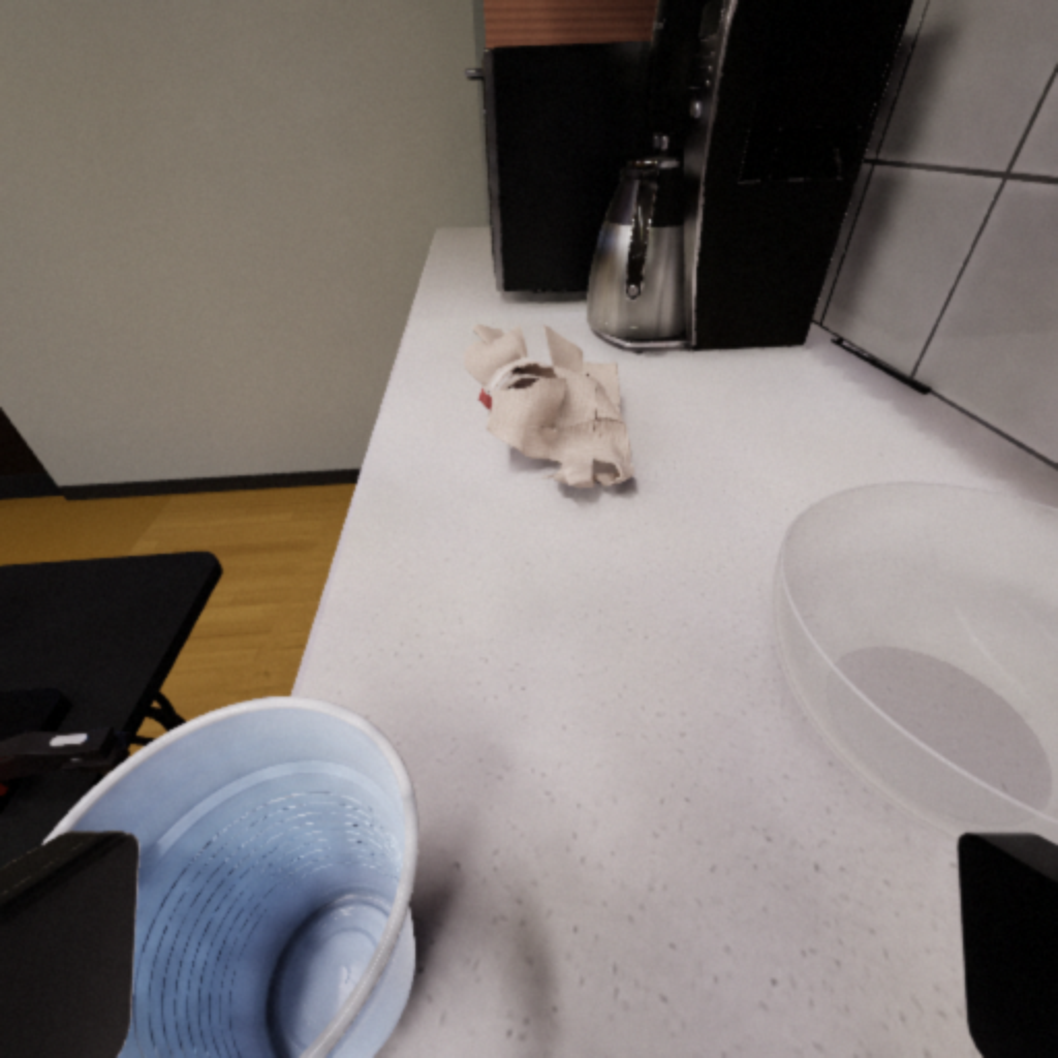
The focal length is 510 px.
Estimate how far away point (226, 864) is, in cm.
17.2
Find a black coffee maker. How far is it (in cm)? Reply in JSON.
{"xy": [786, 127], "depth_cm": 54.0}
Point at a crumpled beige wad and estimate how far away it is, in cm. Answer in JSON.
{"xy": [540, 422], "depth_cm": 44.4}
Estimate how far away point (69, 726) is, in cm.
33.4
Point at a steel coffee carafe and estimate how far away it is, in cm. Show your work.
Location: (651, 267)
Edges: (595, 252), (683, 252)
Size in the image = 683 − 595 = 88 px
Actual size ≈ 11.5 cm
Depth = focal length × actual size / size in the image = 510 × 11.5 / 88 = 66.6 cm
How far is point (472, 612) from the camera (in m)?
0.338
